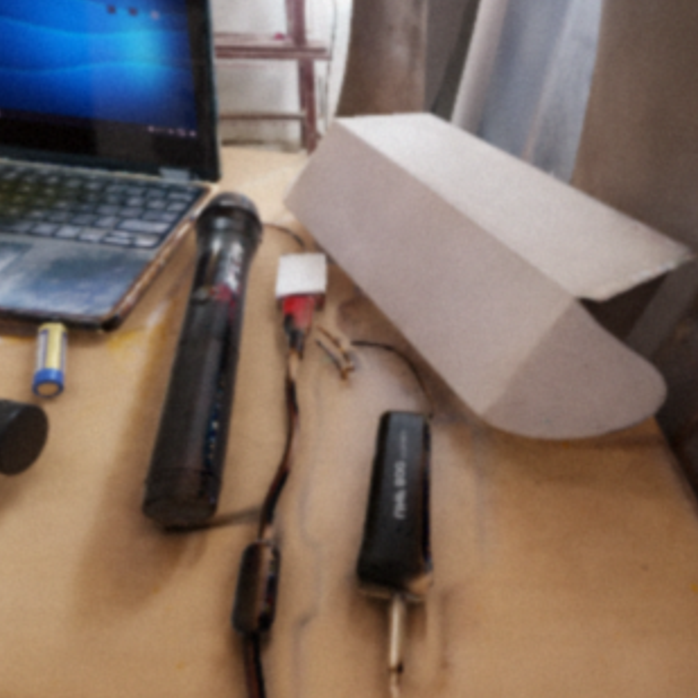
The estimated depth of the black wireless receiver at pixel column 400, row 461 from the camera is 213 mm.
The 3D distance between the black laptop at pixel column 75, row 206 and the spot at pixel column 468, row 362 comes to 352 mm.
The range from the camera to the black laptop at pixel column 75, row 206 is 381 mm.
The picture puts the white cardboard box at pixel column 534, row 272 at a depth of 211 mm.
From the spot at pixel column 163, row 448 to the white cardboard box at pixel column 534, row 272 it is 191 mm.
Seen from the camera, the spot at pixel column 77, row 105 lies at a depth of 409 mm.
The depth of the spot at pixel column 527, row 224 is 242 mm.
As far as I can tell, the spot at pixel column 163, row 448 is 204 mm from the camera.
